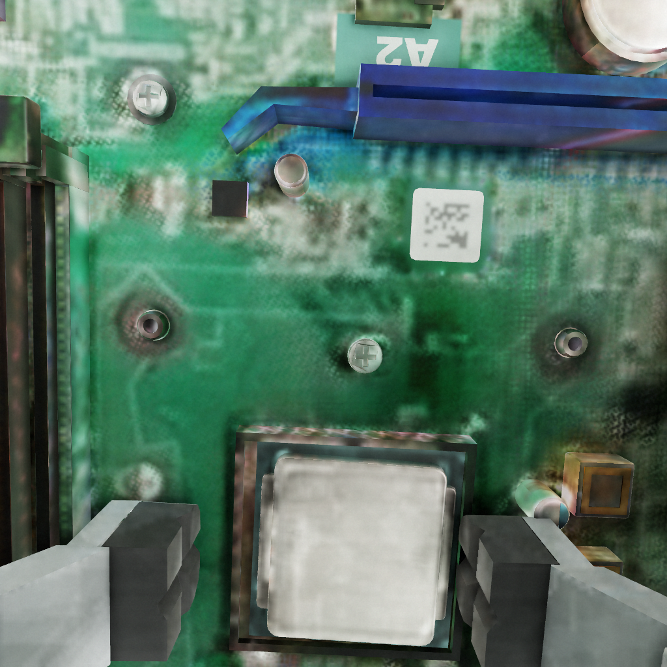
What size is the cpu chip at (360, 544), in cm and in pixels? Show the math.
Real size ≈ 3.6 cm
Opposite edges: (253, 539), (456, 549)
Size in pixels = √((456 - 253)² + (549 - 539)²) = 203 px
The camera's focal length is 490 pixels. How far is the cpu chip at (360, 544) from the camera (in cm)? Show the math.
Depth = focal length · real size / size in pixels = 490 · 3.6 / 203 = 8.7 cm
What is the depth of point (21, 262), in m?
0.08
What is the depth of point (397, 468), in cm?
8.3
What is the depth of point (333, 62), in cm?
8.3
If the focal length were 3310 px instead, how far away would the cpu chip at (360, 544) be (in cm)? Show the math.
Depth = focal length · real size / size in pixels = 3310 · 3.6 / 203 = 58.7 cm
